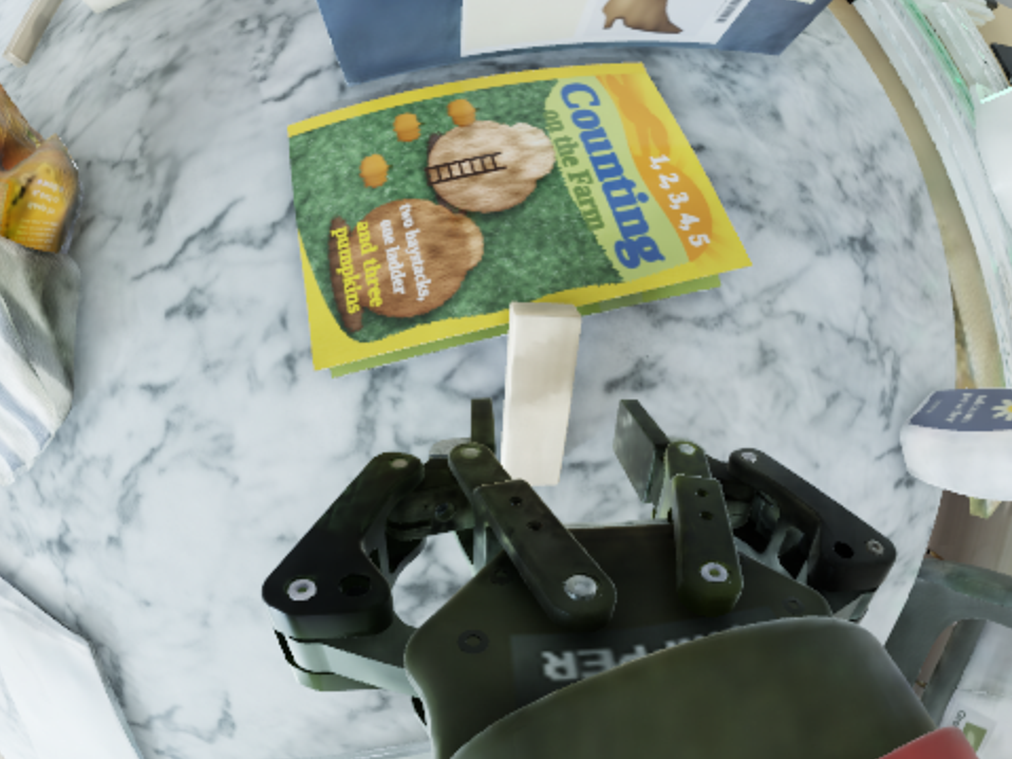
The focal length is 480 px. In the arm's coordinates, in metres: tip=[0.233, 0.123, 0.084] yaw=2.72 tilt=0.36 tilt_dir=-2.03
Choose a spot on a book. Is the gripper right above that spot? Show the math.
Book: at (478, 201)
Spot straight below the gripper: (547, 418)
Error right in the picture: about -0.028 m
Error up in the picture: about 0.092 m
Picture right, in the arm's axes = (cos(yaw), sin(yaw)) = (cos(2.72), sin(2.72)) = (-0.912, 0.409)
Picture up, in the arm's axes = (-sin(yaw), cos(yaw)) = (-0.409, -0.912)
Move = error right * picture right + error up * picture up = -0.028 * (-0.912, 0.409) + 0.092 * (-0.409, -0.912) = (-0.012, -0.095) m
Goal = tip + move = (0.233, 0.123) + (-0.012, -0.095) = (0.221, 0.028) m
Length of the move = sqrt((-0.012)^2 + (-0.095)^2) = 0.096 m
Lined up (within 0.02 m)? 0.096 >= 0.02, so no
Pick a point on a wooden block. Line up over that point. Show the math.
Wooden block: at (529, 402)
Spot straight below the gripper: (547, 418)
Error right in the picture: about -0.008 m
Error up in the picture: about 0.006 m
Picture right, in the arm's axes = (cos(yaw), sin(yaw)) = (cos(2.72), sin(2.72)) = (-0.912, 0.409)
Picture up, in the arm's axes = (-sin(yaw), cos(yaw)) = (-0.409, -0.912)
Move = error right * picture right + error up * picture up = -0.008 * (-0.912, 0.409) + 0.006 * (-0.409, -0.912) = (0.005, -0.009) m
Goal = tip + move = (0.233, 0.123) + (0.005, -0.009) = (0.238, 0.114) m
Length of the move = sqrt(0.005^2 + (-0.009)^2) = 0.010 m
Lined up before moving (within 0.02 m)? 0.010 < 0.02, so yes
